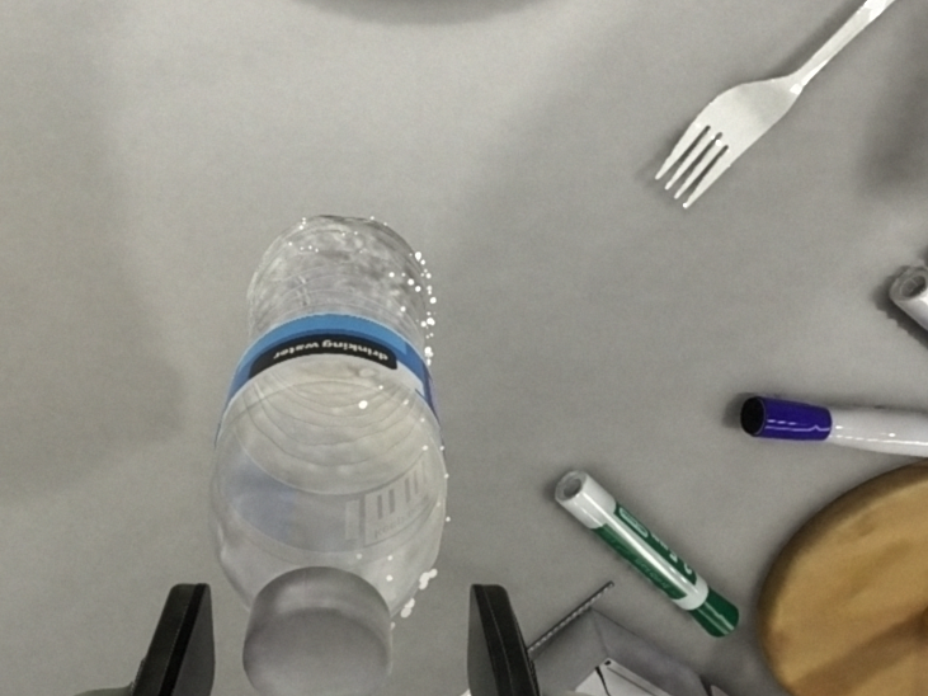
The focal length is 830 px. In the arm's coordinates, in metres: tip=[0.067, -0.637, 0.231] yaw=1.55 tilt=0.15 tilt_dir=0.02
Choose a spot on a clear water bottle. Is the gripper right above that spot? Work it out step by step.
Clear water bottle: pixel (337, 494)
Spot straight below the gripper: (350, 273)
Error right in the picture ≈ -0.001 m
Error up in the picture ≈ 0.012 m (measured in the arm's xy plane; from this camera angle, the point appears below the landing spot)
Picture right, in the arm's axes = (cos(yaw), sin(yaw)) = (cos(1.55), sin(1.55)) = (0.021, 1.000)
Picture up, in the arm's axes = (-sin(yaw), cos(yaw)) = (-1.000, 0.021)
Move = error right * picture right + error up * picture up = -0.001 * (0.021, 1.000) + 0.012 * (-1.000, 0.021) = (-0.012, -0.001) m
Goal = tip + move = (0.067, -0.637) + (-0.012, -0.001) = (0.055, -0.638) m
Distance to move = sqrt((-0.012)^2 + (-0.001)^2) = 0.012 m
Lined up (within 0.02 m)? 0.012 < 0.02, so yes
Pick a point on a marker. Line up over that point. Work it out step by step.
Marker: pixel (874, 431)
Spot straight below the gripper: (350, 273)
Error right in the picture ≈ 0.220 m
Error up in the picture ≈ -0.068 m
Picture right, in the arm's axes = (cos(yaw), sin(yaw)) = (cos(1.55), sin(1.55)) = (0.021, 1.000)
Picture up, in the arm's axes = (-sin(yaw), cos(yaw)) = (-1.000, 0.021)
Move = error right * picture right + error up * picture up = 0.220 * (0.021, 1.000) + (-0.068) * (-1.000, 0.021) = (0.073, 0.219) m
Goal = tip + move = (0.067, -0.637) + (0.073, 0.219) = (0.140, -0.418) m
Distance to move = sqrt(0.073^2 + 0.219^2) = 0.231 m
Lined up before the move (within 0.02 m)? 0.231 >= 0.02, so no
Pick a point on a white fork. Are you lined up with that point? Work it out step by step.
White fork: pixel (759, 100)
Spot straight below the gripper: (350, 273)
Error right in the picture ≈ 0.151 m
Error up in the picture ≈ 0.066 m
Picture right, in the arm's axes = (cos(yaw), sin(yaw)) = (cos(1.55), sin(1.55)) = (0.021, 1.000)
Picture up, in the arm's axes = (-sin(yaw), cos(yaw)) = (-1.000, 0.021)
Move = error right * picture right + error up * picture up = 0.151 * (0.021, 1.000) + 0.066 * (-1.000, 0.021) = (-0.063, 0.152) m
Goal = tip + move = (0.067, -0.637) + (-0.063, 0.152) = (0.004, -0.485) m
Distance to move = sqrt((-0.063)^2 + 0.152^2) = 0.165 m
Lined up (within 0.02 m)? 0.165 >= 0.02, so no
